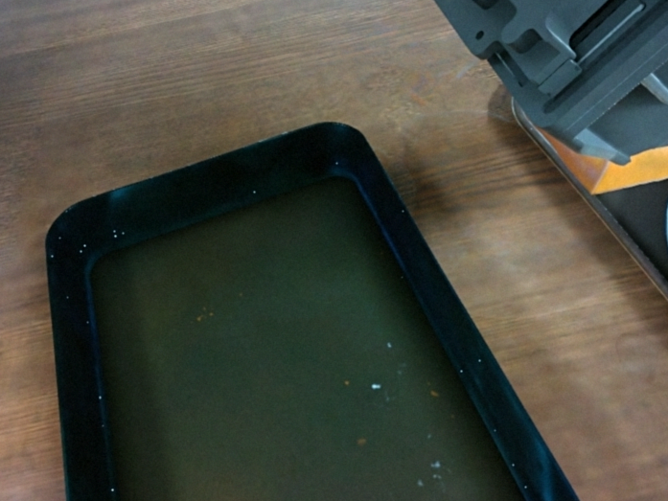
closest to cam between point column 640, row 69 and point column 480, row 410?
point column 640, row 69
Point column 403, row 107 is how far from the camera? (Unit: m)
0.413
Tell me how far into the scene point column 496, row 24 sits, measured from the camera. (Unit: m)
0.147
